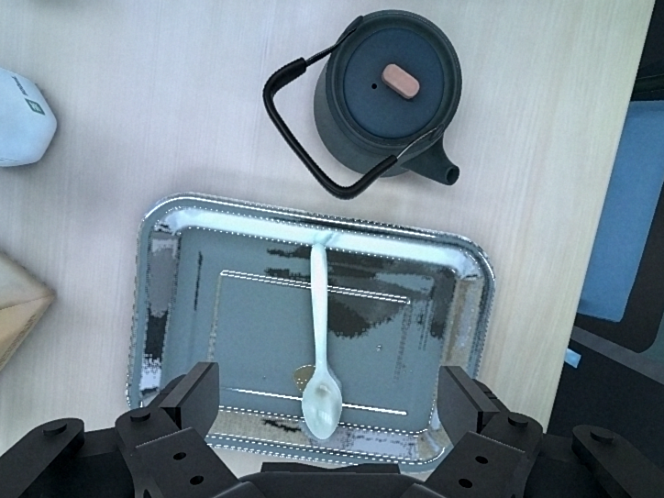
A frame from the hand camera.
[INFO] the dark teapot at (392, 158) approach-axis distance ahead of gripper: 7.1 centimeters.
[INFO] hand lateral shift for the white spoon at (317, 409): Left: 0.9 centimeters.
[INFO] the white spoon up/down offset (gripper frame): Down: 8.4 centimeters.
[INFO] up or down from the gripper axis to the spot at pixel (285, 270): Up.
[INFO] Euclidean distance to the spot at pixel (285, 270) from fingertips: 14.1 centimeters.
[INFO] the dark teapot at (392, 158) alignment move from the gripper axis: Right: 3.6 centimeters, up: 9.9 centimeters.
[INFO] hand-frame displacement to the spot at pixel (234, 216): Left: 6.6 centimeters, up: 6.6 centimeters, forward: 11.8 centimeters.
